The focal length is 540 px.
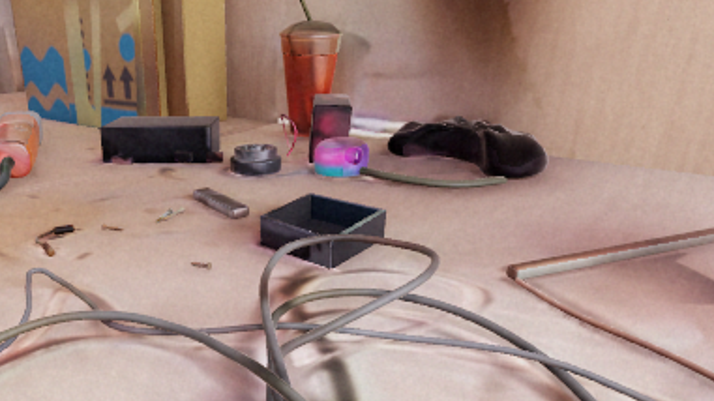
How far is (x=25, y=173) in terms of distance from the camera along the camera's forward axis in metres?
0.585

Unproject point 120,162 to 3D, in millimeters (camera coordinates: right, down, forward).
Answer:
(-313, -52, 665)

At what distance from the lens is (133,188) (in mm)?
571

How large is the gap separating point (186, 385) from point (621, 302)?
0.285 meters

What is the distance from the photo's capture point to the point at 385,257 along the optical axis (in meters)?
0.437

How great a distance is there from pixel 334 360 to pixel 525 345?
0.100 m

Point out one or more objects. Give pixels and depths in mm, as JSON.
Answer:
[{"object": "taped cardboard box", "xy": [147, 10], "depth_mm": 773}, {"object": "black crumpled bag", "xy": [476, 137], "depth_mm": 733}]

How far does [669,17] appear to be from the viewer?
0.708 metres

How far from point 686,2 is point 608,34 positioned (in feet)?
0.231

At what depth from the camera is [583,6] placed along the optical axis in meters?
0.741

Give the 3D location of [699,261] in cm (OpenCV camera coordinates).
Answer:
(24.0, 4.9, 47.4)

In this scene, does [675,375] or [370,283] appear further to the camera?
[370,283]

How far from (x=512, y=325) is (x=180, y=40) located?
2.164 ft

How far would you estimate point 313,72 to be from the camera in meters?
0.825

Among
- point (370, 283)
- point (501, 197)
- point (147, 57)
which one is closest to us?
point (370, 283)

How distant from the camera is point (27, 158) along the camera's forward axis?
581 millimetres

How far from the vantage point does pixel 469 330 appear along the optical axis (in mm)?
342

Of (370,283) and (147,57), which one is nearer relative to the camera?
(370,283)
